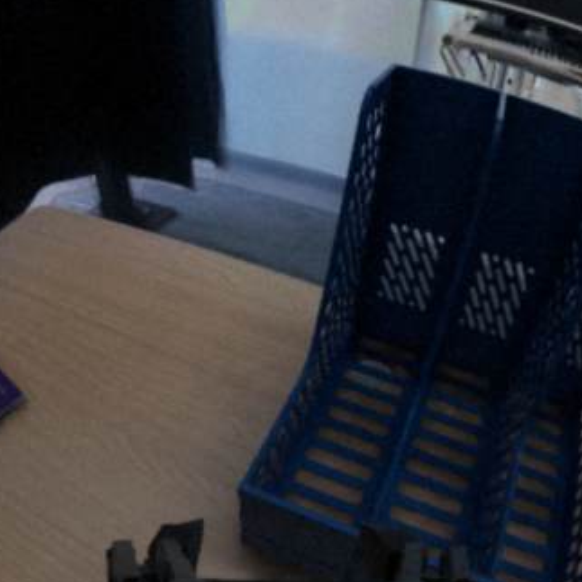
**whats closer to the camera the spot at pixel column 47, row 543 or the spot at pixel column 177, row 359**
the spot at pixel column 47, row 543

**does the camera sit more than 31 inches from the spot at pixel column 575, row 195**
no

**Does the camera see the spot at pixel column 163, row 550 at a greater distance than the spot at pixel column 536, row 307?**
no

**Of the spot at pixel column 449, row 435 and the spot at pixel column 121, row 321, which is a longer way from the camera?**
the spot at pixel column 121, row 321

**How far is the spot at pixel column 536, row 307 to the spot at pixel column 121, row 321? I need it in inches.**
16.1 inches

